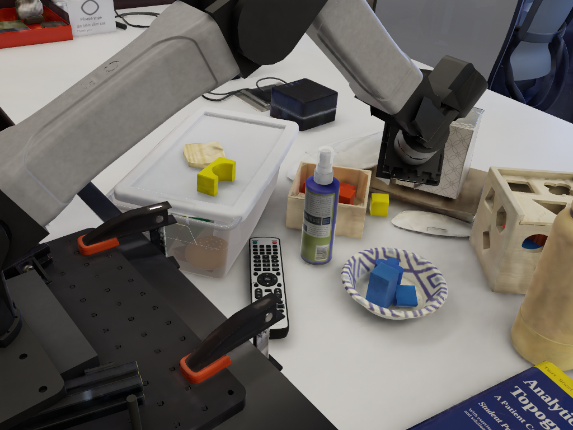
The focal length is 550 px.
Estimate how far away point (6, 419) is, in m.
0.38
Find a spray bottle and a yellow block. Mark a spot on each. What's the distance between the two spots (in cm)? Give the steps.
Spray bottle: at (325, 199), depth ≈ 78.6 cm
Yellow block: at (381, 204), depth ≈ 96.9 cm
Difference in the image plane ≈ 11.1 cm
Depth difference = 96.9 − 78.6 = 18.3 cm
Straight-line distance = √(difference in the image plane² + depth difference²) = √(11.1² + 18.3²) = 21.4 cm
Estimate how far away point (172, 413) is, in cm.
43.5
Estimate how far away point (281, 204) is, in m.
1.00
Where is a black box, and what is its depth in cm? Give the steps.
Position in the image: (312, 100)
Edges: (270, 102), (336, 107)
Size in the image = √((336 − 270)² + (107 − 102)²) = 66 px
Actual size ≈ 15.7 cm
Depth = focal length × actual size ÷ size in the image = 550 × 15.7 ÷ 66 = 130.8 cm
